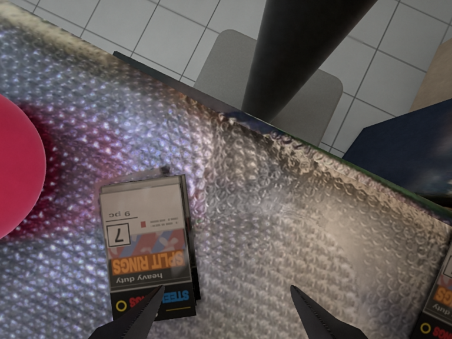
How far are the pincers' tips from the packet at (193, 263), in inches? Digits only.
1.9
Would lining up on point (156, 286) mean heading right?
no
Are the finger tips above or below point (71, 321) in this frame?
above
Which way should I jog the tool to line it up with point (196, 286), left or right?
left
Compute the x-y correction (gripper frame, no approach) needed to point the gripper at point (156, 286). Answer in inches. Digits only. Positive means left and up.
2.3, -0.9
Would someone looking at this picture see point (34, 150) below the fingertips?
no
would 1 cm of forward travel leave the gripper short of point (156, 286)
yes
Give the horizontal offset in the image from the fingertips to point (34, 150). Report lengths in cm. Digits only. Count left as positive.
15.1
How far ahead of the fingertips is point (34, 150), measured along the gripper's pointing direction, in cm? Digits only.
2.2
